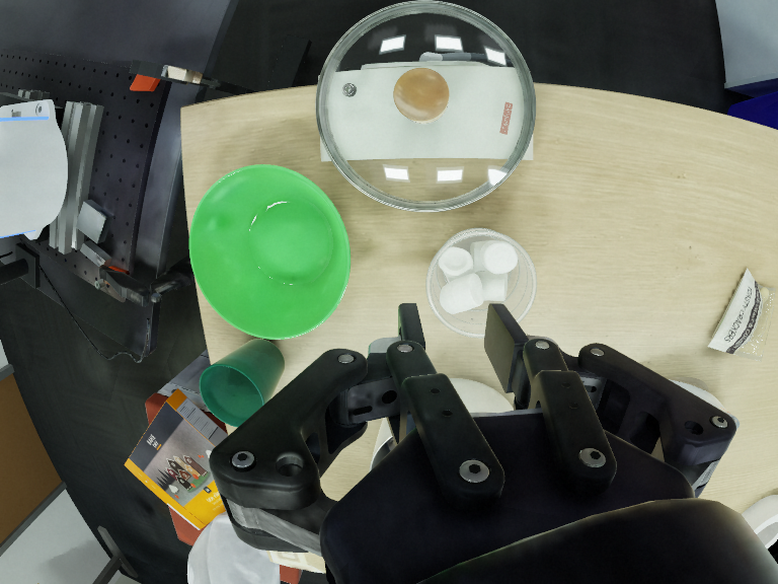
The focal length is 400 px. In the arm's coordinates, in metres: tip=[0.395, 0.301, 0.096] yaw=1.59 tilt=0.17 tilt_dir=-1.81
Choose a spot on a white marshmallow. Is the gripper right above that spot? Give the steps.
White marshmallow: pixel (458, 295)
Where the gripper would land: (450, 246)
Gap right in the picture ≈ 0.009 m
Gap up in the picture ≈ -0.043 m
Picture right, in the arm's axes = (cos(yaw), sin(yaw)) = (cos(1.59), sin(1.59)) = (-0.019, 1.000)
Picture up, in the arm's axes = (-sin(yaw), cos(yaw)) = (-1.000, -0.019)
Move = gap right × picture right + gap up × picture up = 0.009 × (-0.019, 1.000) + (-0.043) × (-1.000, -0.019) = (0.043, 0.010) m
New position = tip + move = (0.395, 0.301) + (0.043, 0.010) = (0.438, 0.311) m
Length of the move = √(0.043² + 0.010²) = 0.044 m
Lined up (within 0.02 m)? 0.044 ≥ 0.02, so no
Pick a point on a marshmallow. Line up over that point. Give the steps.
Marshmallow: pixel (501, 262)
Where the gripper would land: (450, 246)
Gap right in the picture ≈ 0.043 m
Gap up in the picture ≈ -0.010 m
Picture right, in the arm's axes = (cos(yaw), sin(yaw)) = (cos(1.59), sin(1.59)) = (-0.019, 1.000)
Picture up, in the arm's axes = (-sin(yaw), cos(yaw)) = (-1.000, -0.019)
Move = gap right × picture right + gap up × picture up = 0.043 × (-0.019, 1.000) + (-0.010) × (-1.000, -0.019) = (0.009, 0.043) m
New position = tip + move = (0.395, 0.301) + (0.009, 0.043) = (0.404, 0.344) m
Length of the move = √(0.009² + 0.043²) = 0.044 m
Lined up before the move (within 0.02 m)? 0.044 ≥ 0.02, so no
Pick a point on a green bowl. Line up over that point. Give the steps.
Green bowl: pixel (296, 235)
Where the gripper would land: (450, 246)
Gap right in the picture ≈ -0.151 m
Gap up in the picture ≈ -0.007 m, after correcting for the viewing angle (in raw pixels, the point is above the landing spot)
Picture right, in the arm's axes = (cos(yaw), sin(yaw)) = (cos(1.59), sin(1.59)) = (-0.019, 1.000)
Picture up, in the arm's axes = (-sin(yaw), cos(yaw)) = (-1.000, -0.019)
Move = gap right × picture right + gap up × picture up = -0.151 × (-0.019, 1.000) + (-0.007) × (-1.000, -0.019) = (0.010, -0.151) m
New position = tip + move = (0.395, 0.301) + (0.010, -0.151) = (0.405, 0.150) m
Length of the move = √(0.010² + (-0.151)²) = 0.151 m
Lined up before the move (within 0.02 m)? 0.151 ≥ 0.02, so no
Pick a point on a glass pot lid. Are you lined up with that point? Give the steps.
Glass pot lid: pixel (433, 125)
Where the gripper would land: (450, 246)
Gap right in the picture ≈ -0.015 m
Gap up in the picture ≈ 0.093 m
Picture right, in the arm's axes = (cos(yaw), sin(yaw)) = (cos(1.59), sin(1.59)) = (-0.019, 1.000)
Picture up, in the arm's axes = (-sin(yaw), cos(yaw)) = (-1.000, -0.019)
Move = gap right × picture right + gap up × picture up = -0.015 × (-0.019, 1.000) + 0.093 × (-1.000, -0.019) = (-0.093, -0.017) m
New position = tip + move = (0.395, 0.301) + (-0.093, -0.017) = (0.302, 0.284) m
Length of the move = √((-0.093)² + (-0.017)²) = 0.095 m
Lined up (within 0.02 m)? 0.095 ≥ 0.02, so no
